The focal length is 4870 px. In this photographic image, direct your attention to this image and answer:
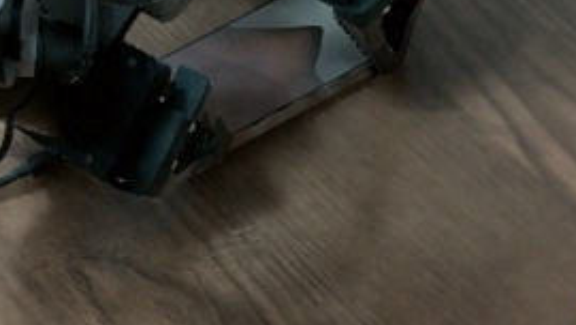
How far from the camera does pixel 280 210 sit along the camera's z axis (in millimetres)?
2477

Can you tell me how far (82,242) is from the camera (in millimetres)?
2454

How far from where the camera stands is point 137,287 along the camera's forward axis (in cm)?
242.6

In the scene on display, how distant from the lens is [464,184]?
2496 mm

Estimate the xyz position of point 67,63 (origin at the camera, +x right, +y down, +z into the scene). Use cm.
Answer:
(-10.9, -4.9, 239.4)

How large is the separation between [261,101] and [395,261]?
136mm

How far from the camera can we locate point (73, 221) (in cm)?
246.8

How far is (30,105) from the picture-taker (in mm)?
2386

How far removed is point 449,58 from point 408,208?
5.16 inches

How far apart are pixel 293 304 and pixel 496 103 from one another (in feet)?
0.65

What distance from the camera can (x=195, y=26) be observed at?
260.3 cm

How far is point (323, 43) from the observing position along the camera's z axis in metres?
2.57

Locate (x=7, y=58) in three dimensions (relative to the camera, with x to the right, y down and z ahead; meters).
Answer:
(-0.132, -0.049, 2.285)

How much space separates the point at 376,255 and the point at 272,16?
0.20 m

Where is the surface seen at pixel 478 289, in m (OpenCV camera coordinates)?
(0.095, 0.063, 2.428)

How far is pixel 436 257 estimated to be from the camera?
2.45 m
